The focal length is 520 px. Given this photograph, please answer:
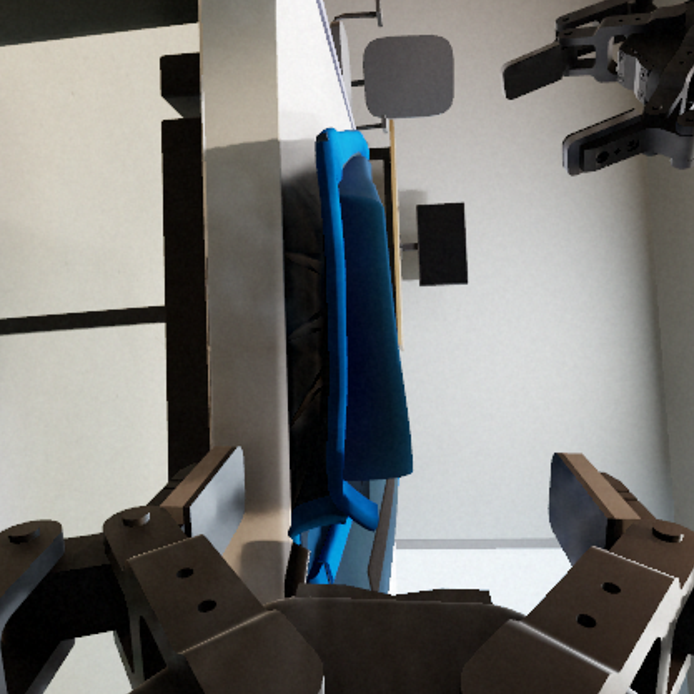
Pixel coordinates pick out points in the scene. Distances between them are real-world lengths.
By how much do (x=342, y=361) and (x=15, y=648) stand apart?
0.093 meters

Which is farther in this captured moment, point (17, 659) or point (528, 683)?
point (17, 659)

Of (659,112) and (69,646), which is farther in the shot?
(659,112)

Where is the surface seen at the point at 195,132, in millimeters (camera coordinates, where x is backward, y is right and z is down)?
(-234, -68, -97)

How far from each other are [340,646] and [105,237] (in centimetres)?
148.8

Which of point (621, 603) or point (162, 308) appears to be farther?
point (162, 308)

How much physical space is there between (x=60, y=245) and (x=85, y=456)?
49.9 cm

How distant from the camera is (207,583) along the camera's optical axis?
76mm

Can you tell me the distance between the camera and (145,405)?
1.548 metres

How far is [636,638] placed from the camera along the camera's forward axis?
0.063 m

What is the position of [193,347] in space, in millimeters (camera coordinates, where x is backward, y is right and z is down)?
(-231, -67, 0)

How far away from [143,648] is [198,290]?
0.558 ft

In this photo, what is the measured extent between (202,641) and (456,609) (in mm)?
37

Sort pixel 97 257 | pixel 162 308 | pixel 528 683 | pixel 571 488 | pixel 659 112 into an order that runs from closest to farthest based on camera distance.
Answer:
pixel 528 683
pixel 571 488
pixel 659 112
pixel 162 308
pixel 97 257

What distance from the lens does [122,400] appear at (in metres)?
1.427

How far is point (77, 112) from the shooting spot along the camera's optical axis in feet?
4.198

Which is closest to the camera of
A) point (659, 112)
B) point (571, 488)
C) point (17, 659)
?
point (17, 659)

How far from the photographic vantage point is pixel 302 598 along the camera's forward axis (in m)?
0.081

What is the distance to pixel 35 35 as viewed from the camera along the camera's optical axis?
23.3 cm

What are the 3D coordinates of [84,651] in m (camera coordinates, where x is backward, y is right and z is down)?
(-1.232, -0.610, 0.707)

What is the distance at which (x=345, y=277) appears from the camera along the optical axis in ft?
0.456

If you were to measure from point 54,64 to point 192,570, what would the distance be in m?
1.463

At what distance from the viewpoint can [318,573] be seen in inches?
7.32
